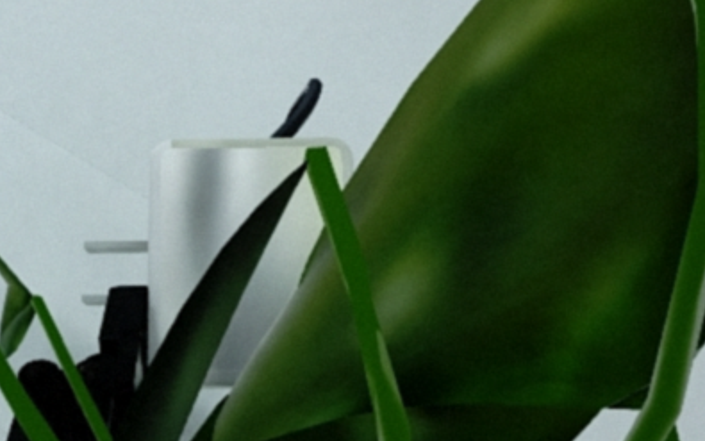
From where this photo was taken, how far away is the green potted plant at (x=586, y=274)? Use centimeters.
7.4 cm.

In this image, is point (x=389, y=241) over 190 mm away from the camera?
Nope.

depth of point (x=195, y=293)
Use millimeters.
47 mm.

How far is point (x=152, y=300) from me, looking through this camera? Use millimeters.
163 mm.

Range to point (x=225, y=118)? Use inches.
14.3 in.

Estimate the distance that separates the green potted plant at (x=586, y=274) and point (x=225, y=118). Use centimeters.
30.4 cm.

